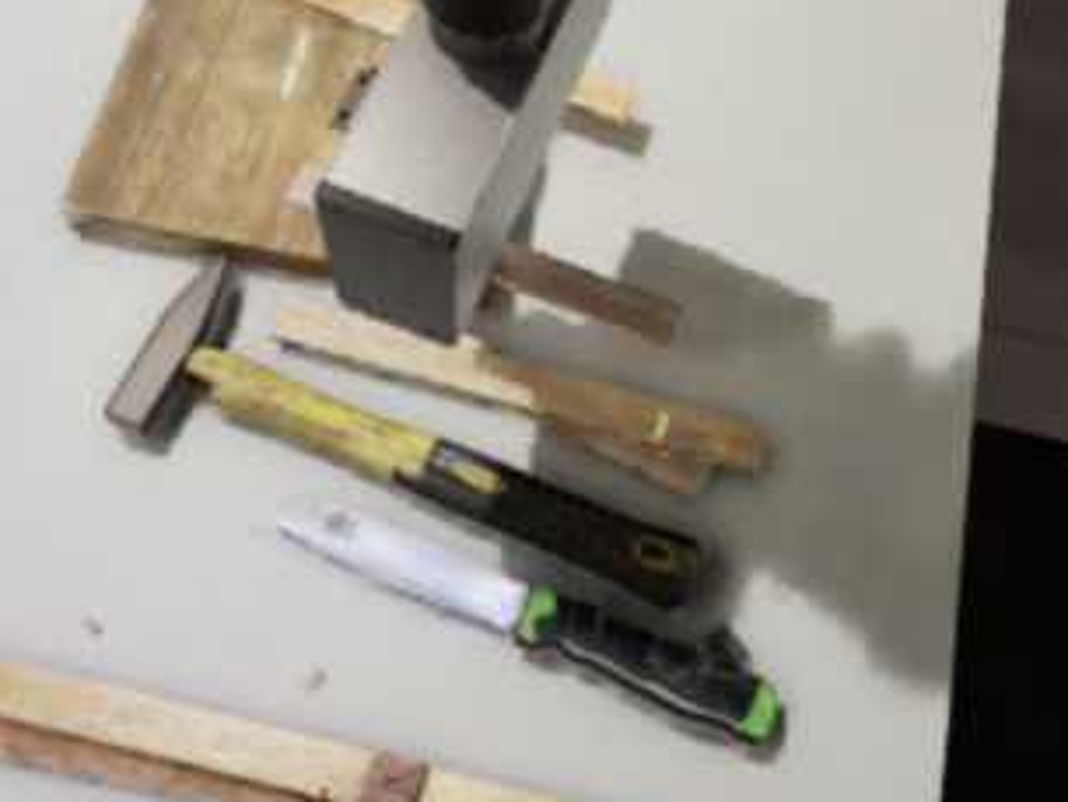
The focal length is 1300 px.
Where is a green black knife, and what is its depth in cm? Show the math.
Position in the image: (716, 698)
Endpoints: (287, 511), (776, 701)
Span in pixels = sqrt((776 - 287)^2 + (701 - 511)^2) = 525 px
Real span ≈ 22.4 cm
Depth = focal length * real span / span in pixels = 1300 * 22.4 / 525 = 55.5 cm
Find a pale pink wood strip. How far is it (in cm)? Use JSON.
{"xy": [642, 323], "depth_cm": 55.6}
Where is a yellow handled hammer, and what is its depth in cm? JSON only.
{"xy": [674, 555], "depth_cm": 56.0}
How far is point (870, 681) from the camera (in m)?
0.578
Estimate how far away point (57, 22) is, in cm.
64.0
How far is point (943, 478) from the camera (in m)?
0.619
